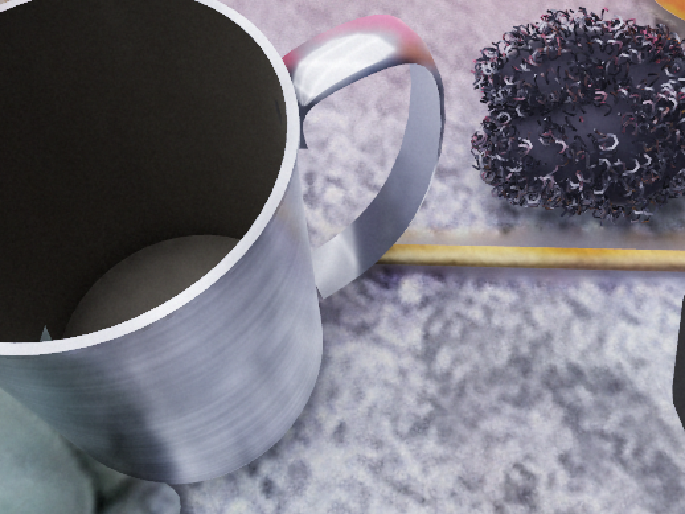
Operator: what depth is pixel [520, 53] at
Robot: 23 centimetres.
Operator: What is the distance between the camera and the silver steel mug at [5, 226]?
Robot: 20 centimetres.
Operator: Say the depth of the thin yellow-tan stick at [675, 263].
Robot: 22 centimetres.
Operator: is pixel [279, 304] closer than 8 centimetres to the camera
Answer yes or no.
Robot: No.
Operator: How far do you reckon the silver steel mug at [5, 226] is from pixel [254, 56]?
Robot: 8 centimetres.
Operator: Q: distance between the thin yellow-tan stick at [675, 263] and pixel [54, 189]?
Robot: 16 centimetres.
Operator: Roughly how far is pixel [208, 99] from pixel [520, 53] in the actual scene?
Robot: 9 centimetres.
